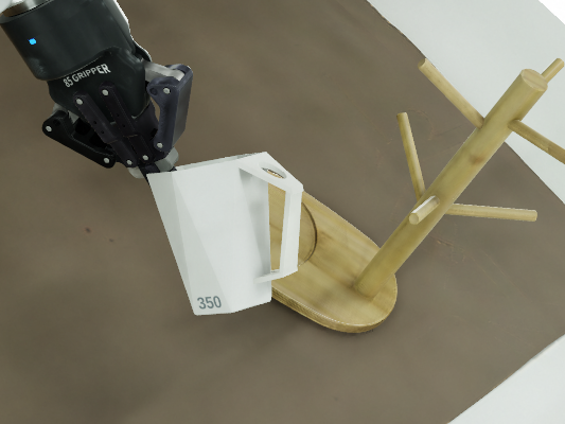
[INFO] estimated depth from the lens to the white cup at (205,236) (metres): 0.723
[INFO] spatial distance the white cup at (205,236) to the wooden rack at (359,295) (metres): 0.293
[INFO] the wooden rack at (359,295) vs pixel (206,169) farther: wooden rack at (359,295)
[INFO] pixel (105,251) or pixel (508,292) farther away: pixel (508,292)
